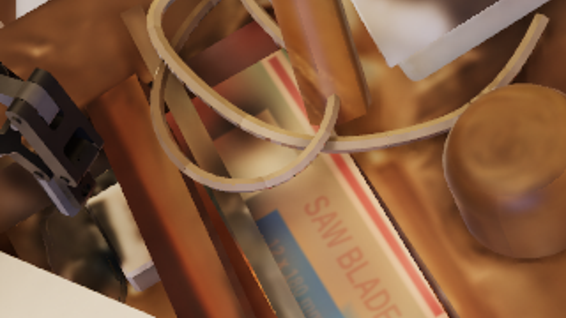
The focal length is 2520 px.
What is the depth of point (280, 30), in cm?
127.3
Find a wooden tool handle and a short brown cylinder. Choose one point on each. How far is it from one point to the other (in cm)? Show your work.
Wooden tool handle: pixel (319, 29), depth ≈ 122.4 cm
Short brown cylinder: pixel (524, 154), depth ≈ 116.2 cm
Gap across the image ≈ 11.6 cm
Depth gap = 122.4 − 116.2 = 6.2 cm
Straight-line distance = √(gap across the image² + depth gap²) = √(11.6² + 6.2²) = 13.2 cm
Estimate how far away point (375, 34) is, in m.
1.22
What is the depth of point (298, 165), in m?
1.22
